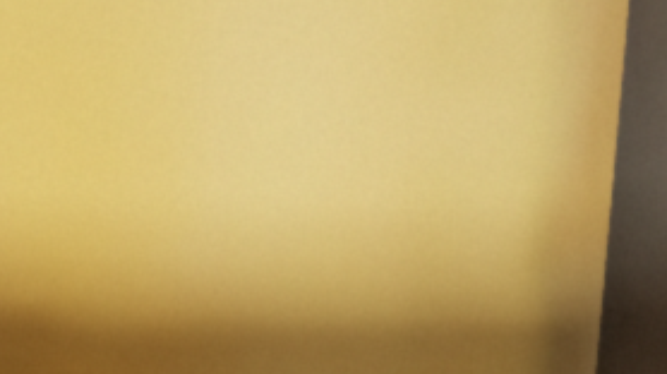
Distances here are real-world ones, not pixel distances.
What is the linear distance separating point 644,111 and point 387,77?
0.044 m

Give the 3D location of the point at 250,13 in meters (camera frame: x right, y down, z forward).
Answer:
(-0.007, -0.014, 0.127)

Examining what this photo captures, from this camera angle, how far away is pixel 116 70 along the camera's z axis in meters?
0.126

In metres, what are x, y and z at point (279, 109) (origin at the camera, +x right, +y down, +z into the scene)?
(-0.005, -0.006, 0.131)

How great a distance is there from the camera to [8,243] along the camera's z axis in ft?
0.425

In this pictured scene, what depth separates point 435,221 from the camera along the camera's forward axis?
13.7 cm

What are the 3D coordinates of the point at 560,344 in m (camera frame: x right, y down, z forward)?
(0.021, 0.015, 0.145)

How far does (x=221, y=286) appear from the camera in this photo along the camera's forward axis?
13.5cm

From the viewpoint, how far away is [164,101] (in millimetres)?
128

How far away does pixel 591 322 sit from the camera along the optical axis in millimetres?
145

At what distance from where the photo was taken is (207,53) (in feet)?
0.418

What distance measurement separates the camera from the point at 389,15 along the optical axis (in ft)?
0.426

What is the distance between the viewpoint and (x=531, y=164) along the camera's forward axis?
138 mm
